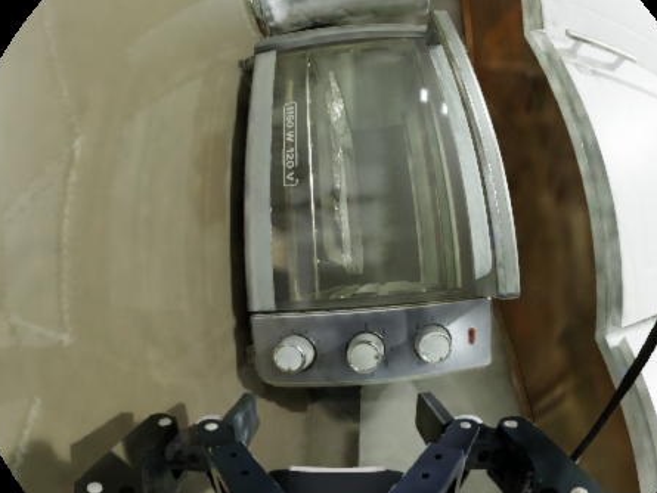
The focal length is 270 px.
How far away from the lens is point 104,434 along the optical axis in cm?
9.6

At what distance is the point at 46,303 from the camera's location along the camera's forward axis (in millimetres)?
85

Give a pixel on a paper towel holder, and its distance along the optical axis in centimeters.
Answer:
(257,15), 33.8 centimeters

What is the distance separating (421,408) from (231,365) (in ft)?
0.706

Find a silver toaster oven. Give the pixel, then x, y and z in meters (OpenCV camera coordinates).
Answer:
(356, 220), at (0.027, -0.025, 0.258)

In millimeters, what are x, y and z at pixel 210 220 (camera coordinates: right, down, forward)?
(-120, -27, 257)

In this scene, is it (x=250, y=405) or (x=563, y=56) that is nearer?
(x=250, y=405)

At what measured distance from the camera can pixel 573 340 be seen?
26.2 cm

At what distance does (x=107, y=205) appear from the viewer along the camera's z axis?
0.135 metres

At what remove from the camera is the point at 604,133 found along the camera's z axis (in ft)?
0.604

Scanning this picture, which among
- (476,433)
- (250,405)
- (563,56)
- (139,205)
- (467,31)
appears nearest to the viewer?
(476,433)

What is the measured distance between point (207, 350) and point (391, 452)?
39.2cm

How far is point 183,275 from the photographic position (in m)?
0.210

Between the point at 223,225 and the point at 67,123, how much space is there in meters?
0.197

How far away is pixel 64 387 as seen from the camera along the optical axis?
8.3 cm

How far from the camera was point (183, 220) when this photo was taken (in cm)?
21.6

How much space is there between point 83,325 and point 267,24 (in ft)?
1.745

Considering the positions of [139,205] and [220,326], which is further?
[220,326]

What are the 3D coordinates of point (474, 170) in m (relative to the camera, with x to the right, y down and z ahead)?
(0.150, -0.080, 0.246)
